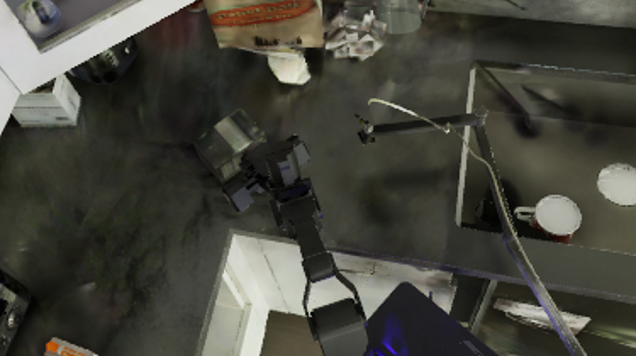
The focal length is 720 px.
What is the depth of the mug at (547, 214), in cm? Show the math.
Physical span: about 8.9 cm
Endpoints: (539, 230), (559, 196)
Apparent span = sqrt((559 - 539)^2 + (230 - 196)^2) = 39 px
Distance = focal length * physical span / apparent span = 720 * 8.9 / 39 = 164.3 cm
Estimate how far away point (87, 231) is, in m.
1.571
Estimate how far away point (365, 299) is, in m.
1.835
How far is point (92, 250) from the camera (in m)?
1.546
